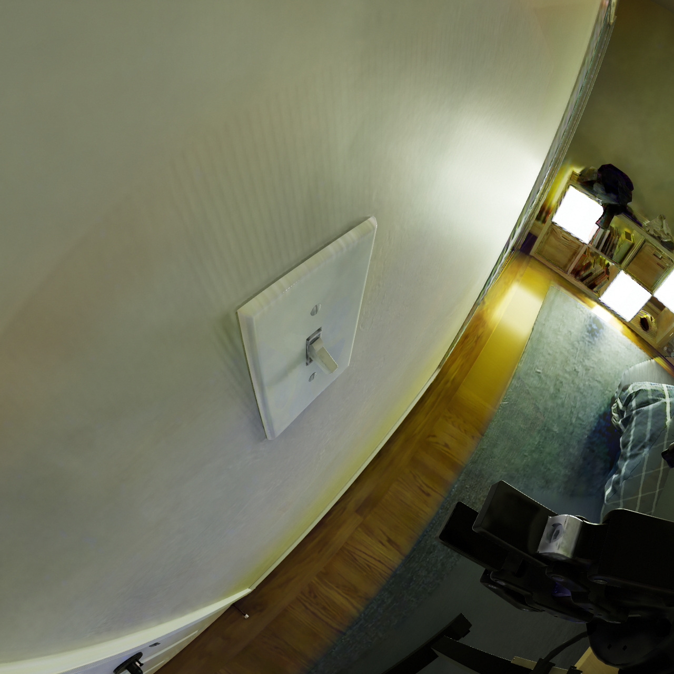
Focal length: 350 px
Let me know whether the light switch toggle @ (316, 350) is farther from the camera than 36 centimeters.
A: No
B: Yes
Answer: A
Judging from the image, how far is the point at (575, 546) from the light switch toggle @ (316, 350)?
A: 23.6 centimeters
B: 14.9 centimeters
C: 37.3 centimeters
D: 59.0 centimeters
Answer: B
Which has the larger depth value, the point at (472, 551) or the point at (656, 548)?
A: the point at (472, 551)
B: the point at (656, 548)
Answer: A
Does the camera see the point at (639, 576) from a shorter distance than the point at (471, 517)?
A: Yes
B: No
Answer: A
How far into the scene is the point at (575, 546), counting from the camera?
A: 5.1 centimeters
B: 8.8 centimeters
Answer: B
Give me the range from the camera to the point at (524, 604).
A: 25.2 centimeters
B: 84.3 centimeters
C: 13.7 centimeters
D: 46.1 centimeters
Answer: C
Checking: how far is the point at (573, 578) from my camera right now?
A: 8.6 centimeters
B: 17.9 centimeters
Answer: A
